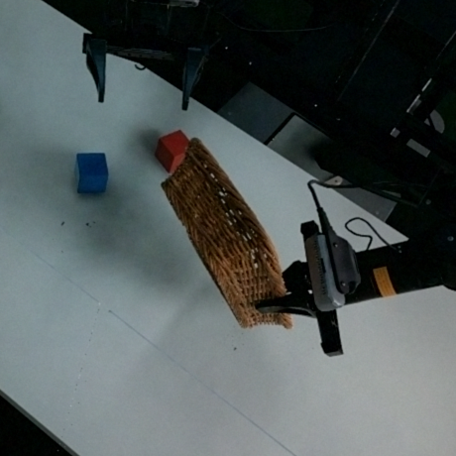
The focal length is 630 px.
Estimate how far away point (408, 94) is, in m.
1.35
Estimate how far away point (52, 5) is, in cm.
249.8
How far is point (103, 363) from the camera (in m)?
0.92
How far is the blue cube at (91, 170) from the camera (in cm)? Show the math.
Real size: about 6.9 cm
Edges: (91, 152), (91, 193)
Apparent size = 193 - 152 = 41 px
Depth = focal length * real size / apparent size = 630 * 6.9 / 41 = 106.0 cm
